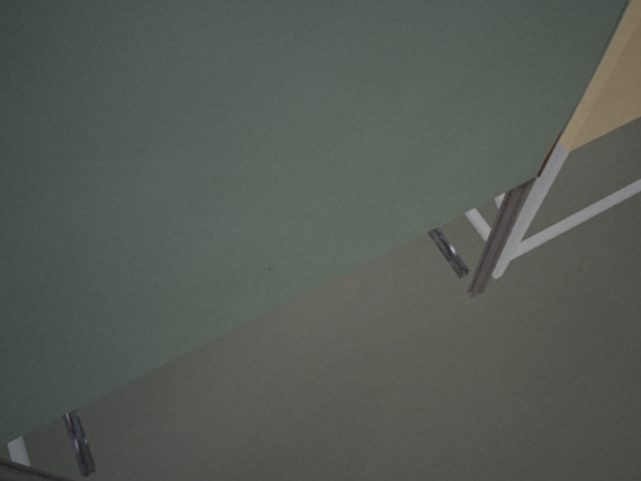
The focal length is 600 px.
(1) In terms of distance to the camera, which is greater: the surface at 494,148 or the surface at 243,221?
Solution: surface at 494,148
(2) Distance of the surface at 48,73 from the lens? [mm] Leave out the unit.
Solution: 522
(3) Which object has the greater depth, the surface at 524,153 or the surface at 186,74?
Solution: surface at 524,153
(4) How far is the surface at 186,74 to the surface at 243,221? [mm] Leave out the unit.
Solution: 292
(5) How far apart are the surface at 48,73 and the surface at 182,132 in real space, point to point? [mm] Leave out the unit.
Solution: 157
